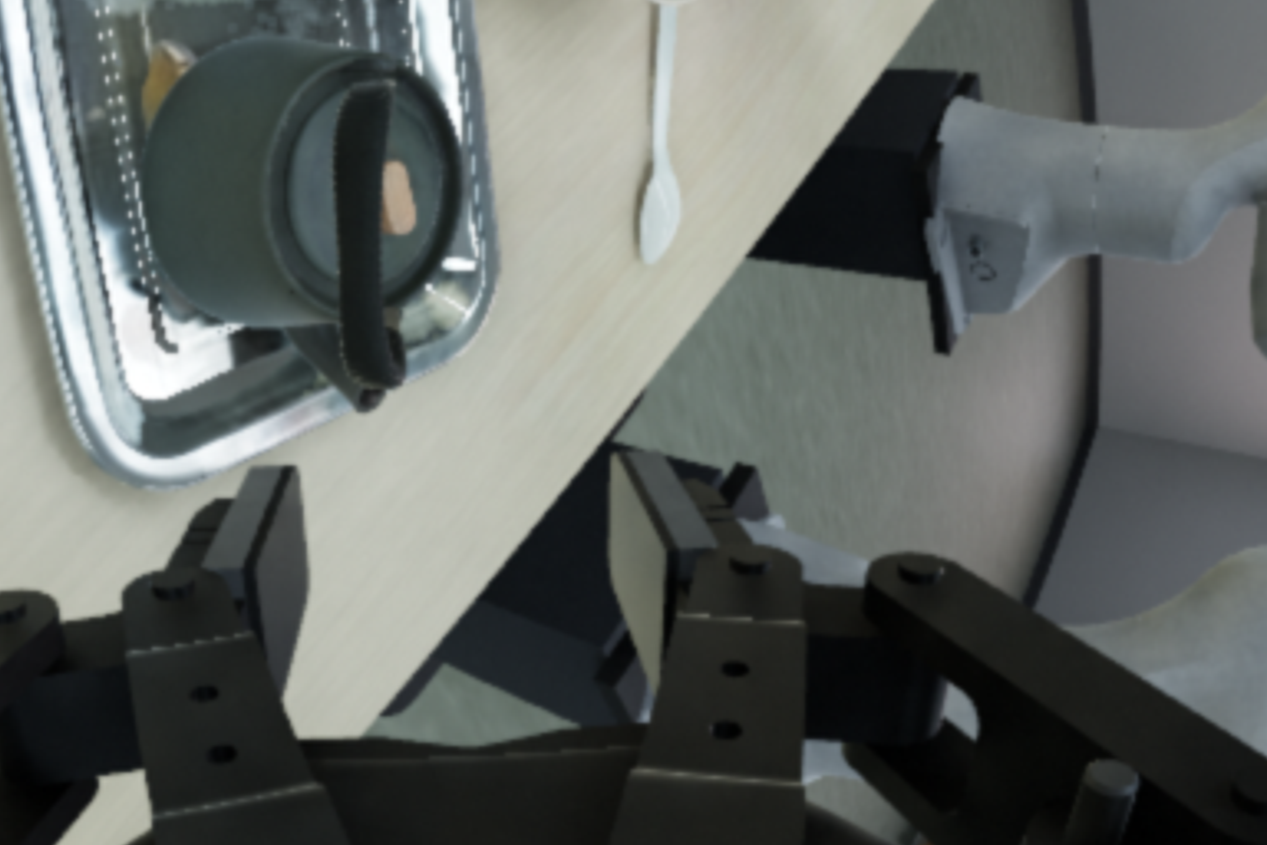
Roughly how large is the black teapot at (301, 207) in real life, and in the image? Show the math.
Real size ≈ 10.1 cm
Endpoints: (142, 151), (445, 258)
Size in the image = √((445 - 142)² + (258 - 151)²) = 321 px
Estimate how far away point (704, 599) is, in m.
0.106
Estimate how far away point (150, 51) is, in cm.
30.8
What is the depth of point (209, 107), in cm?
29.7
